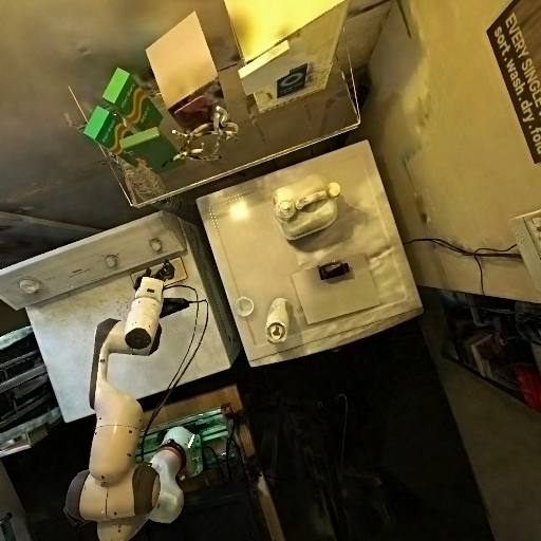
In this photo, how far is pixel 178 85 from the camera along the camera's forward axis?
741 mm

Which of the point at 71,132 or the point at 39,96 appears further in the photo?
the point at 71,132

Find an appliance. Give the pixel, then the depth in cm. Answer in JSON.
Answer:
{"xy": [263, 361], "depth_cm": 123.1}

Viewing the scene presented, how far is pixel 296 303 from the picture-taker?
122.4cm

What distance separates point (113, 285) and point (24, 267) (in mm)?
302

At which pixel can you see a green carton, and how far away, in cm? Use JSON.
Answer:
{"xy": [126, 86], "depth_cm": 74.9}

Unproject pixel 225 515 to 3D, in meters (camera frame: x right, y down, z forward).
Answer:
(-0.178, 0.968, 1.292)

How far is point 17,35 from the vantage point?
25.31 inches

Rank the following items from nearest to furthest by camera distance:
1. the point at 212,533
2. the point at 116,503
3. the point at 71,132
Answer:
the point at 116,503 → the point at 71,132 → the point at 212,533

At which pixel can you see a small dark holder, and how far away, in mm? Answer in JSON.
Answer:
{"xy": [336, 265], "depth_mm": 1159}

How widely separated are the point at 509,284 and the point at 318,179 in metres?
0.605

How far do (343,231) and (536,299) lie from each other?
59.8 cm

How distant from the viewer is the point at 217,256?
1.230m

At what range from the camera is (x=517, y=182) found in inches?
28.63

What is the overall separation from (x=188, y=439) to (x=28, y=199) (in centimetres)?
119.7

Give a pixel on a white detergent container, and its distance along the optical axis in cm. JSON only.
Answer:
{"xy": [278, 317], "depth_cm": 106.7}

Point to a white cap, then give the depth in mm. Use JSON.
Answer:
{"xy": [247, 305], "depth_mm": 1230}

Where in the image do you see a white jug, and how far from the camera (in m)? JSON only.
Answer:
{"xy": [298, 221], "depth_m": 1.032}

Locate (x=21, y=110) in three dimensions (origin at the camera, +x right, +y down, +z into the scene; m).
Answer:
(-0.643, -0.414, 0.843)

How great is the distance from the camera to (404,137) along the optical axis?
114.3 centimetres

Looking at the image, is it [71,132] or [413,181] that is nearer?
[71,132]

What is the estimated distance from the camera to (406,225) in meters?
1.389

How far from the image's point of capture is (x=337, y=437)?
7.312 ft
